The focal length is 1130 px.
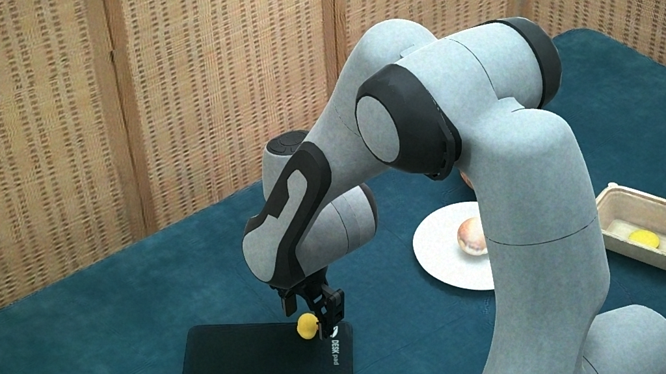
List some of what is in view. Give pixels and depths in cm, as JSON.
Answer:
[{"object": "yellow chick toy", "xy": [311, 326], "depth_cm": 167.3}]

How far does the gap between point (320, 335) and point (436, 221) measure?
1.069ft

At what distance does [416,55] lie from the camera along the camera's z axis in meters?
1.074

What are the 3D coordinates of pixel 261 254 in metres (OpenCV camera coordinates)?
(-0.088, 0.082, 1.382)

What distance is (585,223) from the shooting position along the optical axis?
40.96 inches

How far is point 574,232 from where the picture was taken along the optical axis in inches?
40.74

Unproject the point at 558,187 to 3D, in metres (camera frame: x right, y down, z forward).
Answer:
(0.203, 0.000, 1.021)

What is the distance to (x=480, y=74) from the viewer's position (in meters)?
1.059

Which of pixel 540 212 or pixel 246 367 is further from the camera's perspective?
pixel 246 367

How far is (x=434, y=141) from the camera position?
1.037 meters

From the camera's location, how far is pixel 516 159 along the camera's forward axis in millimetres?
1017

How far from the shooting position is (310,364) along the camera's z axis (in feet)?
5.413

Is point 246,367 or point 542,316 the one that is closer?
point 542,316

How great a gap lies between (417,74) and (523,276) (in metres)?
0.212

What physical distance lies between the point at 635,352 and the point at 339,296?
0.546 meters

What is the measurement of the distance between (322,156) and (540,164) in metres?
0.308

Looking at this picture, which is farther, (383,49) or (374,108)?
(383,49)

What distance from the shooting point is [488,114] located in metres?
1.054
